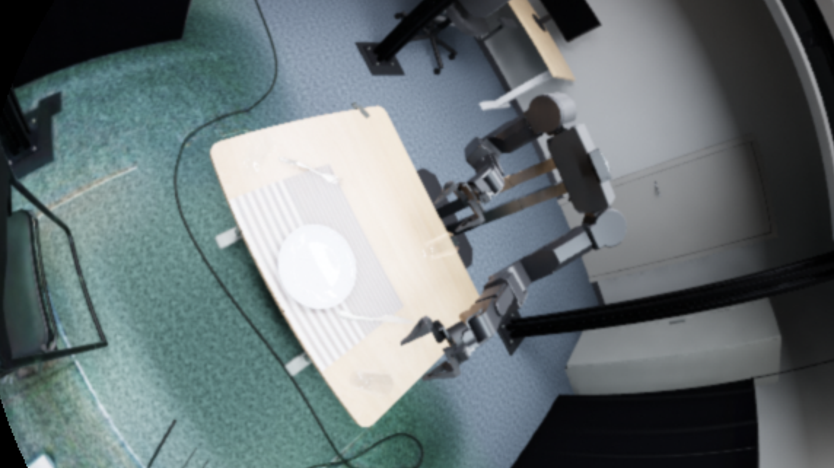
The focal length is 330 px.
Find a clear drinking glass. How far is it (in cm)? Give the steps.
Pixel: (432, 251)
Edges: (421, 252), (457, 240)
Apparent span = √((457 − 421)² + (252 − 240)²) = 38 px
Physical span ≈ 11.3 cm
Depth = focal length × physical span ÷ apparent span = 330 × 11.3 ÷ 38 = 98.1 cm
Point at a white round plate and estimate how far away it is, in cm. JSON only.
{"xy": [315, 283], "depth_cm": 72.8}
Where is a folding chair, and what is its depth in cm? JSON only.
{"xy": [96, 344], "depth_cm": 60.7}
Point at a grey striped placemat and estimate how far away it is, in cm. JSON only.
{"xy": [325, 341], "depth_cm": 71.6}
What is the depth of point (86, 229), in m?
0.694
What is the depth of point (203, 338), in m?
1.014
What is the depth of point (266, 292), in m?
1.260
